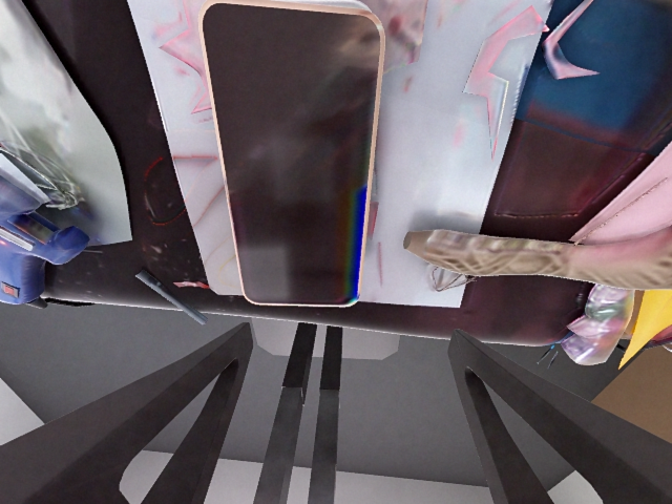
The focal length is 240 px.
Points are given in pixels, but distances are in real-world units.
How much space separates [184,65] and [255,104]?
0.068 meters

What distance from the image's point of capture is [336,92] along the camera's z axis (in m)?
0.107

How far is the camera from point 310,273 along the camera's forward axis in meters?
0.149

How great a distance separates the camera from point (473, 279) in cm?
18.2

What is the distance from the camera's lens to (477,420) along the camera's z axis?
8.4cm

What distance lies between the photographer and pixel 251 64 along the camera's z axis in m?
0.102

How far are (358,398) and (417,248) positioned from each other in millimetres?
1772

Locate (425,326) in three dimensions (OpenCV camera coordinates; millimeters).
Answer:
(79, 65, 212)

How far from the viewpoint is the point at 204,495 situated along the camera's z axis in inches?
3.00

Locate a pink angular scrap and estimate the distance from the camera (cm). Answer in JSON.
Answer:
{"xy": [526, 25], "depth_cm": 11.9}

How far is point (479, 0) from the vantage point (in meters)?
0.116

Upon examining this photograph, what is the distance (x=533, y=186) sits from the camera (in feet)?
0.514

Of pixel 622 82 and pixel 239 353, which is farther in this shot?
pixel 622 82

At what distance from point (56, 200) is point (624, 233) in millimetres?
375

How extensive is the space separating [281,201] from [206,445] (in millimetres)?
104

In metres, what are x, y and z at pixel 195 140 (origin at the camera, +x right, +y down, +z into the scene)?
(-0.088, -0.070, 0.152)

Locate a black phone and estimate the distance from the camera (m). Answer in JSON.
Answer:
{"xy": [281, 161], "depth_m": 0.119}

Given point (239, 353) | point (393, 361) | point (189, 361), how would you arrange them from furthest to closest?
1. point (393, 361)
2. point (239, 353)
3. point (189, 361)

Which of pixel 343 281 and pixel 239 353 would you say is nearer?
pixel 239 353
